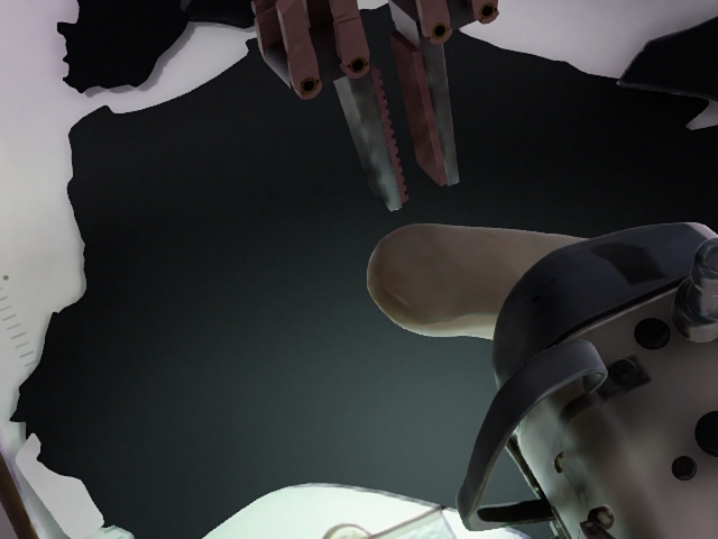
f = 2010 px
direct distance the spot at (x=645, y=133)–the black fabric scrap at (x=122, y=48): 9.4 inches
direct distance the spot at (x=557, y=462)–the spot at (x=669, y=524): 1.8 inches
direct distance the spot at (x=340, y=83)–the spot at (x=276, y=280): 6.6 inches
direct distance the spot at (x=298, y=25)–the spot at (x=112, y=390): 8.8 inches
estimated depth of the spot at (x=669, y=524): 22.4 inches
